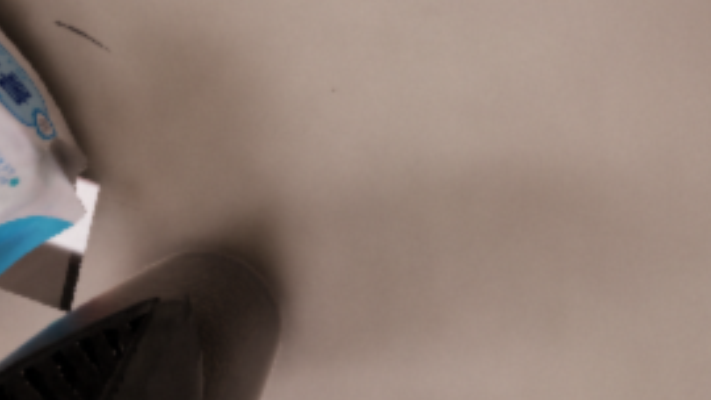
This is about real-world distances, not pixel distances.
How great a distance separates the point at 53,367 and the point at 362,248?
0.16 m

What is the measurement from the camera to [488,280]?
252mm

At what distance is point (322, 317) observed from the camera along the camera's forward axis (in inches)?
10.62

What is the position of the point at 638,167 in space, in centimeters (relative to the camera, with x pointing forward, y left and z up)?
(22.8, -10.1, 1.2)

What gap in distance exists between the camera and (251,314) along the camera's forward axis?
24.2cm

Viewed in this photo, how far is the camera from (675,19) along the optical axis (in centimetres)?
21.1

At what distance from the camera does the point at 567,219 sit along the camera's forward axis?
0.783 ft

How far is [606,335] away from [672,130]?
0.08m

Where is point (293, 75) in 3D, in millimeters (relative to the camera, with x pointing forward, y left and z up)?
(242, 22, 46)

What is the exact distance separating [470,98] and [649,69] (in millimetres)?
62

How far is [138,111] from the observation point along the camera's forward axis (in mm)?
258

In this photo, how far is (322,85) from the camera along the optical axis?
241 mm

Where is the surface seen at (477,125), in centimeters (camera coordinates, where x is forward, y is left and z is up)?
(23.4, -4.5, 2.7)

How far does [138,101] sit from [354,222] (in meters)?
0.10

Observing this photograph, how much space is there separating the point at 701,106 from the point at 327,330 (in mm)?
164

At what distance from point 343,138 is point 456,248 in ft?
0.20

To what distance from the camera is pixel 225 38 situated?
0.24 metres

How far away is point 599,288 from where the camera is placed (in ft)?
0.80
